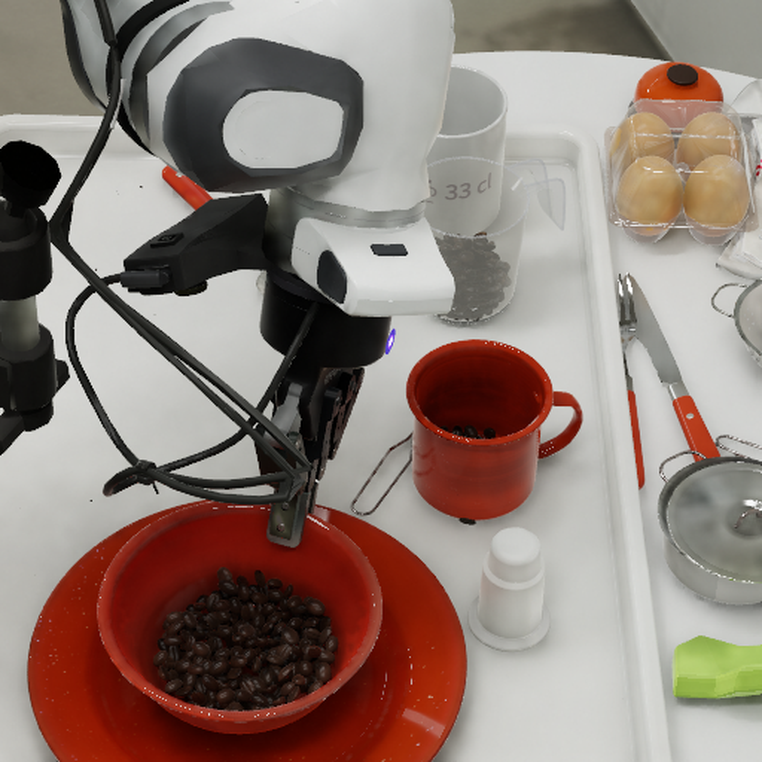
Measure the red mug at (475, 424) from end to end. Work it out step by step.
Real size ~ 11.2 cm
Edges: (420, 495), (530, 355)
Size in pixels = sqrt((530 - 420)**2 + (495 - 355)**2) = 178 px
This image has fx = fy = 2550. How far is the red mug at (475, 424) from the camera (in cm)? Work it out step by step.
Depth = focal length * real size / size in pixels = 2550 * 11.2 / 178 = 160.4 cm
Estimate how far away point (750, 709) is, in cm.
151.6
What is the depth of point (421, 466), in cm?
159.8
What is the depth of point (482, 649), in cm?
153.6
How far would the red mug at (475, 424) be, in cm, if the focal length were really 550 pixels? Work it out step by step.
Depth = focal length * real size / size in pixels = 550 * 11.2 / 178 = 34.6 cm
